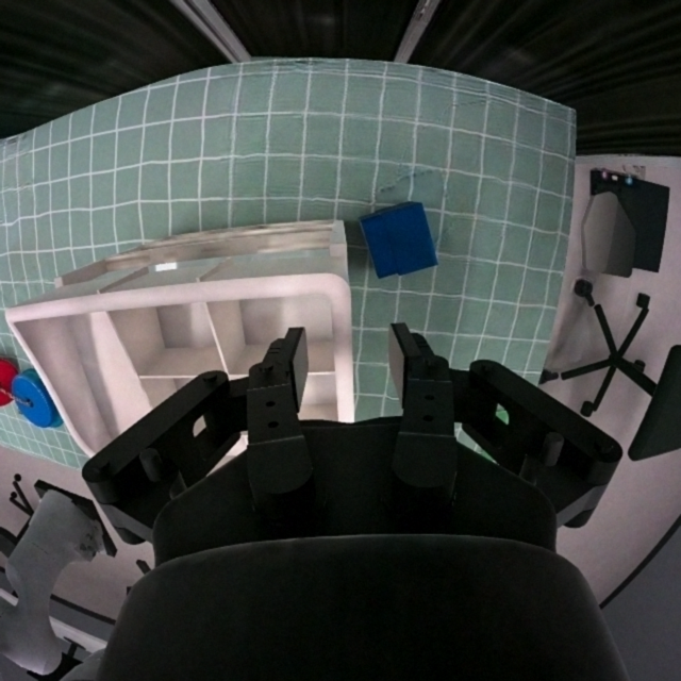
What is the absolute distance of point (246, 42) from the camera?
0.67m

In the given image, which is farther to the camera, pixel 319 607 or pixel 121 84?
pixel 121 84

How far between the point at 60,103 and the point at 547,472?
1015 mm

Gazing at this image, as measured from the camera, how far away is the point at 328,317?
208 mm

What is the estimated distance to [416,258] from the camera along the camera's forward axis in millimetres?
321

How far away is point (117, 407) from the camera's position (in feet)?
0.78

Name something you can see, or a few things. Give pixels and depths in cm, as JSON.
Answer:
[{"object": "blue disc", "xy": [44, 417], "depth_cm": 44.6}, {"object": "dark grey panel", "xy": [613, 245], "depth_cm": 103.2}, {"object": "blue toy block", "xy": [407, 251], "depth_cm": 31.9}, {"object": "office chair", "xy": [659, 414], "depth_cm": 79.3}]

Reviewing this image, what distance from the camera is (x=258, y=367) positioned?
0.12m

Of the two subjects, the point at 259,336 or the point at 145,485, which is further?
the point at 259,336

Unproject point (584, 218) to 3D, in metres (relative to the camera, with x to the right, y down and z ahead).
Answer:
(0.884, -0.441, 1.013)

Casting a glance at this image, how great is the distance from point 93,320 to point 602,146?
1.11 m

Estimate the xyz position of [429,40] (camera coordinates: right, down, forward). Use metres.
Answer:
(0.199, -0.672, 0.574)

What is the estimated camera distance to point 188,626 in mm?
21

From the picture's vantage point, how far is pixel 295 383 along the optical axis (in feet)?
0.41

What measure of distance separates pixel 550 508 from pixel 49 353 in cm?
27.6

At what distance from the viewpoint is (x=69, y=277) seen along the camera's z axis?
0.21 m

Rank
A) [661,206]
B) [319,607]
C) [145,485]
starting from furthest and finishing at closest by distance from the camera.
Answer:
1. [661,206]
2. [145,485]
3. [319,607]

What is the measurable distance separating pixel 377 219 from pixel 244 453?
0.28 m
